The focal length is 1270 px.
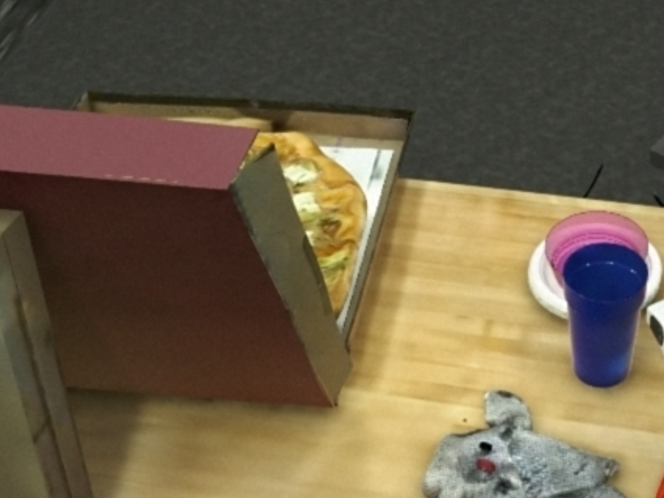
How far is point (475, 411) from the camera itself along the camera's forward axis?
1.368m

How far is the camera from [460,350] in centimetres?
143.6

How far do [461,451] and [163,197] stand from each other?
440 millimetres

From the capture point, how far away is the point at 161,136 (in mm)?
1037

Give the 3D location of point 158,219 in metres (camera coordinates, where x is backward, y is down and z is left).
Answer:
(-1.083, -0.024, 0.142)

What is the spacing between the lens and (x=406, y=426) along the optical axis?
136.5cm

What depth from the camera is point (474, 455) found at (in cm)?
130.3

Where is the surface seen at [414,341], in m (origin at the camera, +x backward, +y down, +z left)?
(-1.456, 0.106, -0.097)

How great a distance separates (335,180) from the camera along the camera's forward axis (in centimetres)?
165.6

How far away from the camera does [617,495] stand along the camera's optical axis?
1241mm

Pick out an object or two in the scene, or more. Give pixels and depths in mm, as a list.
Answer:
- cardboard pizza box (171,220): 1081 mm
- blue cup (608,319): 1275 mm
- grey animal hand puppet (503,478): 1244 mm

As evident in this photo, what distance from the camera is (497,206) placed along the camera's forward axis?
160.6 cm
